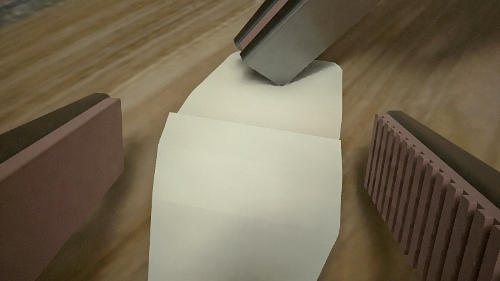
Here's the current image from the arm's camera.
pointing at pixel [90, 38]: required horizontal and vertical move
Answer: left 2.5 in and up 0.8 in
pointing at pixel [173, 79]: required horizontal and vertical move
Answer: left 1.1 in and up 0.3 in
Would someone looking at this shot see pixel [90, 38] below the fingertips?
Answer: no
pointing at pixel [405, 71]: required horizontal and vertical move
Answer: right 2.3 in and up 0.3 in
